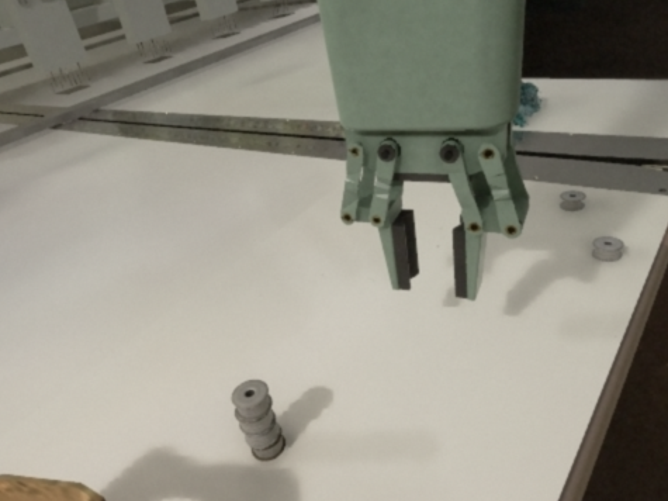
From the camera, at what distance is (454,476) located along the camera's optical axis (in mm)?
284

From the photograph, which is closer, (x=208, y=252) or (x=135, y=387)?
(x=135, y=387)

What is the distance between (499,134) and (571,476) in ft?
0.60

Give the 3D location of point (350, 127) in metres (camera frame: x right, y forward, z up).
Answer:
(0.009, 0.285, 0.067)

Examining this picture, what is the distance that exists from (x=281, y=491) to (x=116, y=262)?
36.8 cm

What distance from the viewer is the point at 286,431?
32.9 cm

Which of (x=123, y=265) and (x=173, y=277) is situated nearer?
(x=173, y=277)

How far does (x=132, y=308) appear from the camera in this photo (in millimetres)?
481

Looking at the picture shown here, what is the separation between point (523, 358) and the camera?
34.9 cm

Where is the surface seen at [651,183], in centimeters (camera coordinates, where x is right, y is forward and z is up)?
(30.9, 51.4, 6.5)

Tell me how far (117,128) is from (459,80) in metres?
0.99

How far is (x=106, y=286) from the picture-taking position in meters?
0.53

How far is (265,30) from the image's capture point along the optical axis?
1940mm

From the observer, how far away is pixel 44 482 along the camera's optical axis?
7.98 inches

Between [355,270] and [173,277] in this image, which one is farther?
[173,277]

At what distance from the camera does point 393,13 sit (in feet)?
0.79

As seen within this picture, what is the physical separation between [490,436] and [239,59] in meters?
1.42
